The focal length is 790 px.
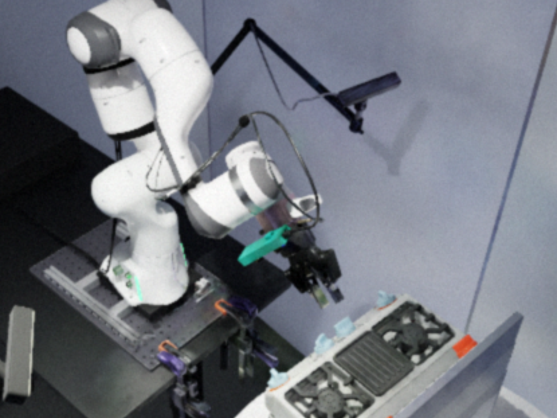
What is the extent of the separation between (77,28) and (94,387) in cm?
78.3

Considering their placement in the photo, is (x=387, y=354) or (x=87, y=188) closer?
(x=387, y=354)

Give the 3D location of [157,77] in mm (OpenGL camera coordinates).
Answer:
(-215, 234, -1410)

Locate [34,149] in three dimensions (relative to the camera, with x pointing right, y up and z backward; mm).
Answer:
(-689, 166, -2228)

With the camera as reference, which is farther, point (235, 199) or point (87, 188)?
point (87, 188)

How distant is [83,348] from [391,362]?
74.9 centimetres

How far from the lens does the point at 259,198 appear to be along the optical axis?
142.3 cm

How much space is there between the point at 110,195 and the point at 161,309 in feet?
1.24

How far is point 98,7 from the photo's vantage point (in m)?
1.46

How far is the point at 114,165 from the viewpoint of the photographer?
1.63 m

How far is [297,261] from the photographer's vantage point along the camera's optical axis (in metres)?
1.55

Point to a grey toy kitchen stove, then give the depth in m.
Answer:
[428,413], 1.264 m

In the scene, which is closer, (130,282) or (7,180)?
(130,282)

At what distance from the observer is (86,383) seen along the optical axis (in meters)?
1.74

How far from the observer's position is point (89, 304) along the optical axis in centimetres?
185.9

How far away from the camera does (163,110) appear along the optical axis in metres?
1.43

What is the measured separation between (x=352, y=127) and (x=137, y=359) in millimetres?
747

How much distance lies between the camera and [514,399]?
1855 millimetres
